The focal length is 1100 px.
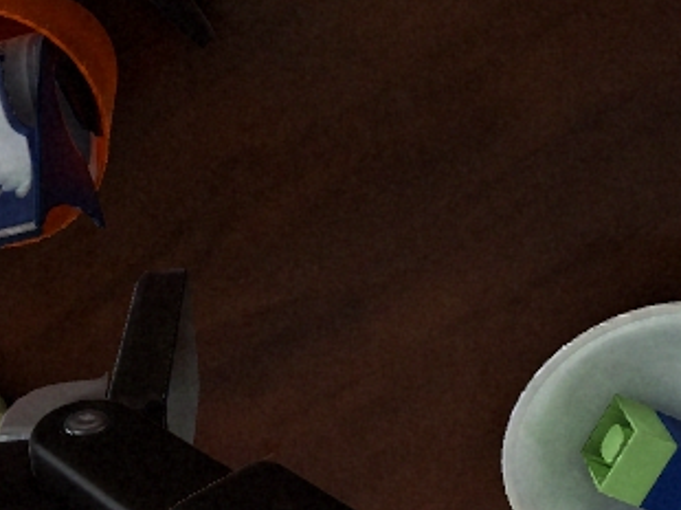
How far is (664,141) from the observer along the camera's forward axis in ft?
1.413

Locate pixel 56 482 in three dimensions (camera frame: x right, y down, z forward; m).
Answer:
(-0.028, 0.022, 0.106)

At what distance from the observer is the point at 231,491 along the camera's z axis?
9.3 cm

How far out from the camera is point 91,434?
10.9cm

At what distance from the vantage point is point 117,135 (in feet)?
1.394

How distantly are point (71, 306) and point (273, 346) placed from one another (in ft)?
0.283

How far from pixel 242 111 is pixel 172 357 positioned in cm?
30.1

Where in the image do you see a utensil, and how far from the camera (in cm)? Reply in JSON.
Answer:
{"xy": [203, 34], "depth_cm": 38.5}

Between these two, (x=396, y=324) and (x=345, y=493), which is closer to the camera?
(x=396, y=324)

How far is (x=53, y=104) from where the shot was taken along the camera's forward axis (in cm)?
31.9

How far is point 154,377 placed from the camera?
0.408 feet

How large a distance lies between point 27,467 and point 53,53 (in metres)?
0.239

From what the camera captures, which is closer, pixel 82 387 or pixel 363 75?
pixel 82 387

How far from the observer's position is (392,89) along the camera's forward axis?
420mm

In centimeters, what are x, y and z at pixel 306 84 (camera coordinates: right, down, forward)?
(-1.3, -6.5, 41.8)

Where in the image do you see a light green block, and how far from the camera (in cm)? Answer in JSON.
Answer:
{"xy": [629, 453], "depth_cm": 44.6}

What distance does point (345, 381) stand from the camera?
0.473 meters

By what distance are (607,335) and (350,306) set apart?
0.341 ft
